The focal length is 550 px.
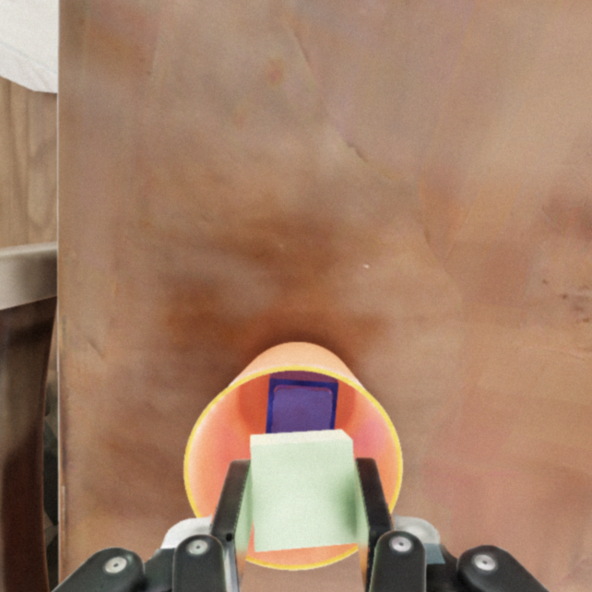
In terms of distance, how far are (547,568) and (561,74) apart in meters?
0.248

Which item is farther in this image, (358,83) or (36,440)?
(36,440)

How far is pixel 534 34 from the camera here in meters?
0.248

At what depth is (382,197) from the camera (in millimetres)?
260

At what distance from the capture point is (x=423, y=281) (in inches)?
10.47

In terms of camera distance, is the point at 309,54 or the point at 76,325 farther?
the point at 76,325

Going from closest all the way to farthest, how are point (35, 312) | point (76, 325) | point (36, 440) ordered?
point (76, 325) < point (35, 312) < point (36, 440)

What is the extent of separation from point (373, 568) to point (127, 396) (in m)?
0.183

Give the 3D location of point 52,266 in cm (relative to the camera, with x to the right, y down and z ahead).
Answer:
(-13.6, -1.6, 31.3)

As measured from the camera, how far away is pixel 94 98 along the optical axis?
10.09 inches

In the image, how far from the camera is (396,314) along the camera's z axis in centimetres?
26.9

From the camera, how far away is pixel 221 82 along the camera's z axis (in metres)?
0.254

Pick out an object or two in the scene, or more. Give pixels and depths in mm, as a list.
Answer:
- green block (294, 476): 168 mm

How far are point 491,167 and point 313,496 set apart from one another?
0.568ft

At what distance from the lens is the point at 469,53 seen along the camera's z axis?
0.250 metres

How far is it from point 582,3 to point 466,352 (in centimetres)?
16.5

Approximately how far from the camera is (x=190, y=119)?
0.843 ft

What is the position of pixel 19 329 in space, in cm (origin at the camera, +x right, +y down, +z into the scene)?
(-15.5, 1.9, 31.6)
